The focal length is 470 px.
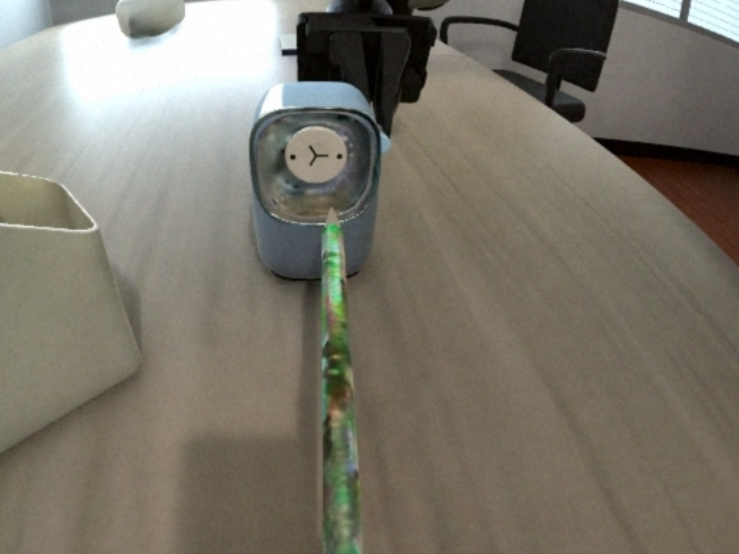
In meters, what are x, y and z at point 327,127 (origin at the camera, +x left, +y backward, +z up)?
(0.017, -0.187, 0.062)

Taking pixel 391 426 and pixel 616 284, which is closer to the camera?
pixel 391 426

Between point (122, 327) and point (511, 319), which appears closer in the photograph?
point (122, 327)

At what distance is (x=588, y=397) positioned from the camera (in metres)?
0.19

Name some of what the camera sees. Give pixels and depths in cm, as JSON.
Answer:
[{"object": "white pen holder", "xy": [17, 268], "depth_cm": 12.0}, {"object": "light blue pencil sharpener", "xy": [299, 167], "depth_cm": 19.4}]

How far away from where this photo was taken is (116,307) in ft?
0.53

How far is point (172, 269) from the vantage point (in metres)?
0.24

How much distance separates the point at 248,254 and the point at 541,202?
0.689 feet

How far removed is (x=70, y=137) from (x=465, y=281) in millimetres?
409

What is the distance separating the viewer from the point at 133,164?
340mm

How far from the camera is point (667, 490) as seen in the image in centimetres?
15.3

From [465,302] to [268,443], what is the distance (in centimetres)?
12.1

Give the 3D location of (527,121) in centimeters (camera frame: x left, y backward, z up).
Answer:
(-17.2, -47.1, 16.7)

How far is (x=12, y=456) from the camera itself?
0.14 meters

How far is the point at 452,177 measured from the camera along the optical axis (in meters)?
0.34

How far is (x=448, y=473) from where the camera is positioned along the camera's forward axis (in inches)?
6.31

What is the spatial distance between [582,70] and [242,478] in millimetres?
1857

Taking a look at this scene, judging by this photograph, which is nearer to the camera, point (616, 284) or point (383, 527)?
point (383, 527)
